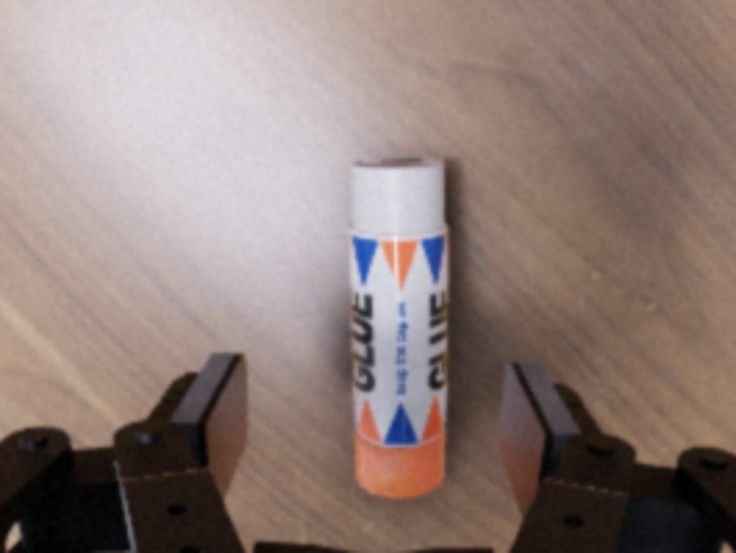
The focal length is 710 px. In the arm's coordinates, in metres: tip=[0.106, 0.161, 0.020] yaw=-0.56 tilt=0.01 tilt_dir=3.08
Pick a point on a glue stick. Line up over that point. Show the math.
Glue stick: pixel (392, 357)
Where the gripper would land: (376, 343)
Offset right in the image ≈ 0.005 m
Offset up in the image ≈ -0.003 m
Image right, in the arm's axes = (cos(yaw), sin(yaw)) = (cos(-0.56), sin(-0.56)) = (0.847, -0.531)
Image up, in the arm's axes = (-sin(yaw), cos(yaw)) = (0.531, 0.847)
Move = offset right · image right + offset up · image up = 0.005 · (0.847, -0.531) + (-0.003) · (0.531, 0.847) = (0.003, -0.005) m
Goal = tip + move = (0.106, 0.161) + (0.003, -0.005) = (0.109, 0.156) m
Length of the move = √(0.003² + (-0.005)²) = 0.006 m
Already lined up (within 0.02 m)? 0.006 < 0.02, so yes
